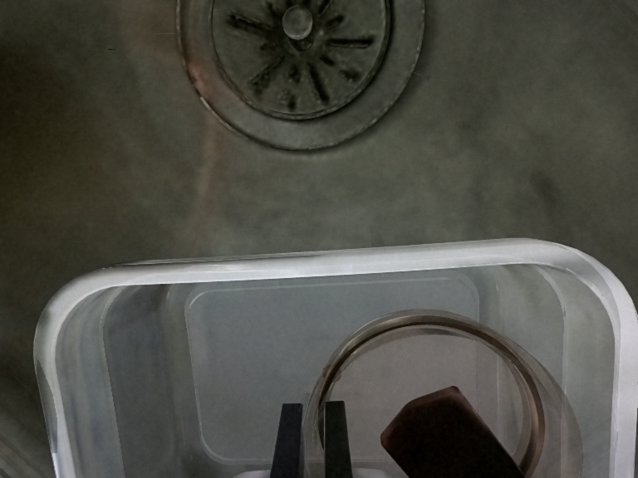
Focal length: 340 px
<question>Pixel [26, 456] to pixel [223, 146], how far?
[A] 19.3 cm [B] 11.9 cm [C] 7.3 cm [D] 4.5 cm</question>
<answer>[A] 19.3 cm</answer>
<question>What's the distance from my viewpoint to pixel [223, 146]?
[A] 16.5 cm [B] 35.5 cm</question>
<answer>[A] 16.5 cm</answer>
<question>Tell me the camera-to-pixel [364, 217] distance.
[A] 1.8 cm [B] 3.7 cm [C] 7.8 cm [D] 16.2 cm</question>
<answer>[D] 16.2 cm</answer>
